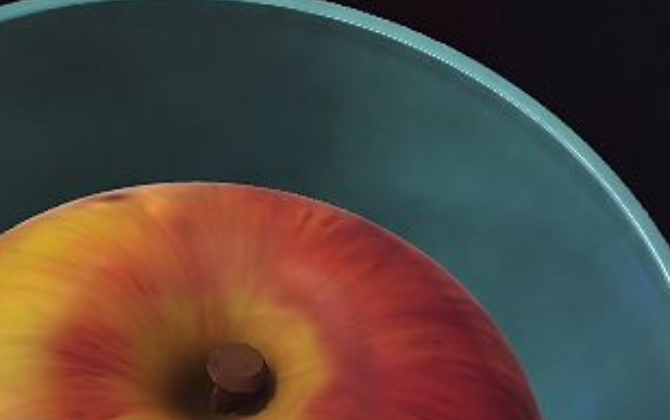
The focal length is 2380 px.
Need depth of point (571, 51) from the camera. (Unit: mm)
362 millimetres
Check whether the distance from the camera to point (129, 64) exceeds 610 millimetres.
no
Could you estimate how far point (523, 44) is from the camera? (Unit: mm)
362 millimetres
